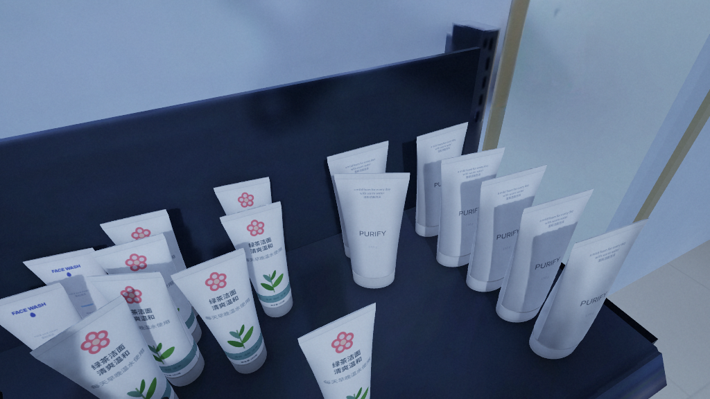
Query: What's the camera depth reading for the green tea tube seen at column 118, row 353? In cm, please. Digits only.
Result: 27.0
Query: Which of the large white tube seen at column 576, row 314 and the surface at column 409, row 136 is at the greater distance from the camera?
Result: surface at column 409, row 136
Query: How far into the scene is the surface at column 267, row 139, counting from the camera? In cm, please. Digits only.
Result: 40.1
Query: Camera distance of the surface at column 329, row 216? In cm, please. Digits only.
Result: 50.6
